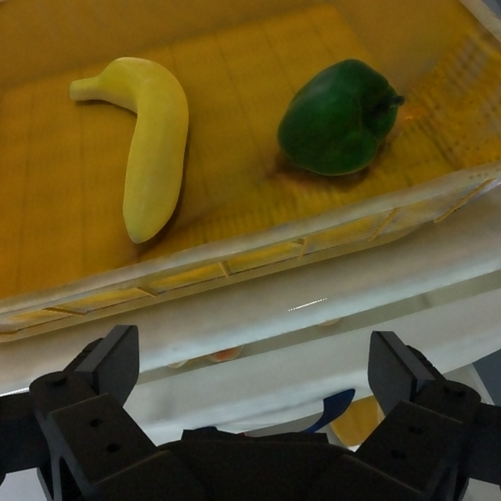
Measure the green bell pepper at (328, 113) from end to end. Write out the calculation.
Actual size ≈ 6.1 cm
Edge pixels: (296, 93), (378, 145)
Size in pixels = √((378 − 296)² + (145 − 93)²) = 97 px
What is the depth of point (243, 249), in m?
0.18
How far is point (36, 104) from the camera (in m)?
0.36
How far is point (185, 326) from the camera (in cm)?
23.9
